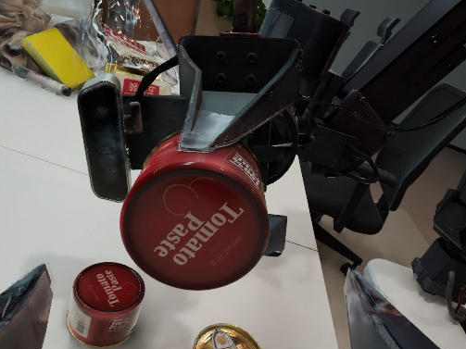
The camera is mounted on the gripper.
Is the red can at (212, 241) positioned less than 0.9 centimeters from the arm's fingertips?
no
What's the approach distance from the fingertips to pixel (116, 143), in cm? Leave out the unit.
11.9
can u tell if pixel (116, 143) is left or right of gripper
left
